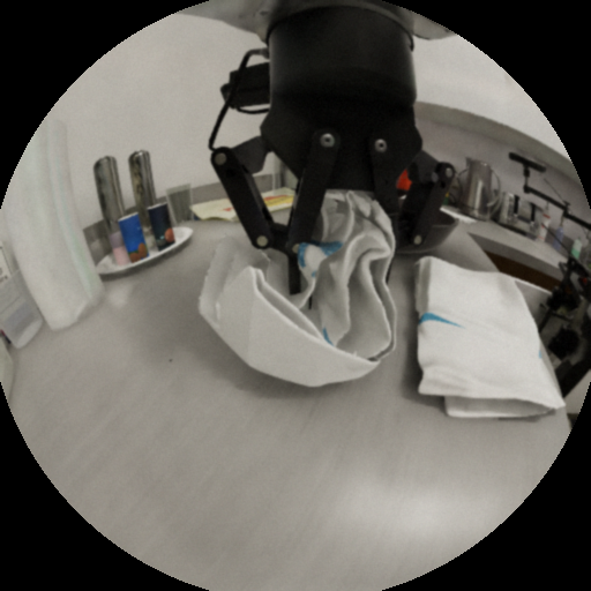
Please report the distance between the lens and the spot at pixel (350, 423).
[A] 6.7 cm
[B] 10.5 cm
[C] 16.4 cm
B
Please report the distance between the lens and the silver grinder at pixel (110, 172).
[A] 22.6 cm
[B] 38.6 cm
A
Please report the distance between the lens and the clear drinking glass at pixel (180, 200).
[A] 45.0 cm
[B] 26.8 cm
A
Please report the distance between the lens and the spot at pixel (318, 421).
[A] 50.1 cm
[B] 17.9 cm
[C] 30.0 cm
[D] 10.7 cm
D
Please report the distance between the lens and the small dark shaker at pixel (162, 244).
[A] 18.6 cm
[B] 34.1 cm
B
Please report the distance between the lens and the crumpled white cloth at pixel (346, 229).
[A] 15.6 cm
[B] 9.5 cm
B
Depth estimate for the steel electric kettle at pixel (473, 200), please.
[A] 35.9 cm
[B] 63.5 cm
B
